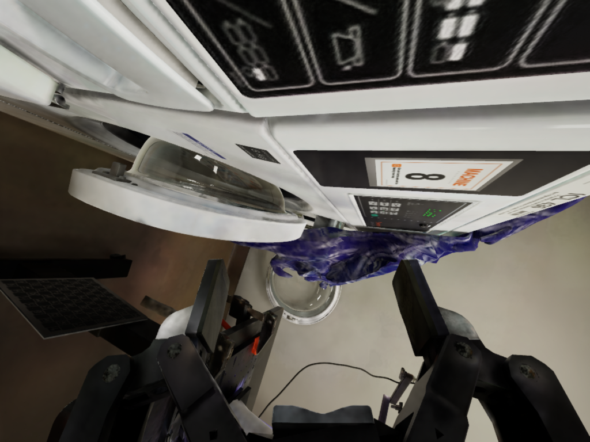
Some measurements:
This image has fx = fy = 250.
[INFO] spatial distance the spot at 49,427 to the spot at 555,427 (centimetres): 158.9
[INFO] range to the spot at 171,246 (centimetres): 132.4
[INFO] closest to lens, the spot at 547,289 or the spot at 533,169: spot at 533,169
[INFO] the spot at 59,140 depth (from camera) (centimetres): 78.6
[INFO] farther of the spot at 555,427 and the spot at 49,427: spot at 49,427
[INFO] viewer distance to the spot at 556,228 (centimetres): 131.0
[INFO] real distance the spot at 59,140 to the spot at 547,289 (centimetres): 214.3
